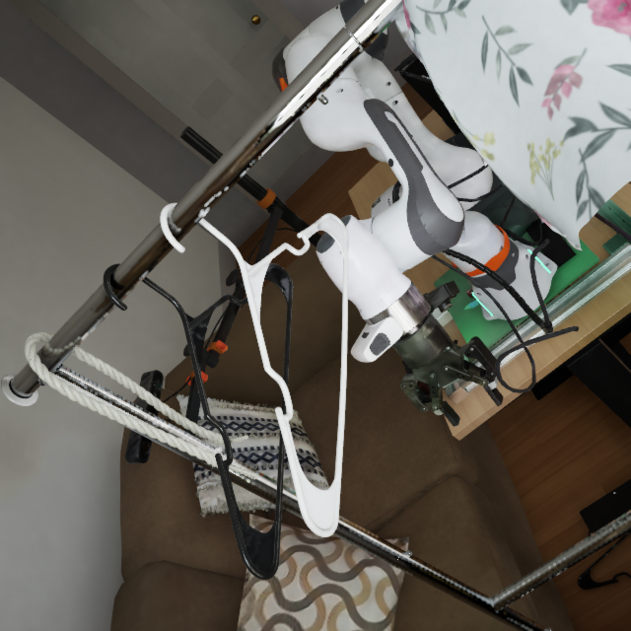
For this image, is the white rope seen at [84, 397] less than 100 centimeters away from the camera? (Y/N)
Y
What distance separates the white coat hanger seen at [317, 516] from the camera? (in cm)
54.4 centimeters
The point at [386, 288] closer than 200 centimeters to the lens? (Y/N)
Y
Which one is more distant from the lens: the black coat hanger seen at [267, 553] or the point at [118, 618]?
the point at [118, 618]
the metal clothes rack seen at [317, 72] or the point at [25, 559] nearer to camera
the metal clothes rack seen at [317, 72]
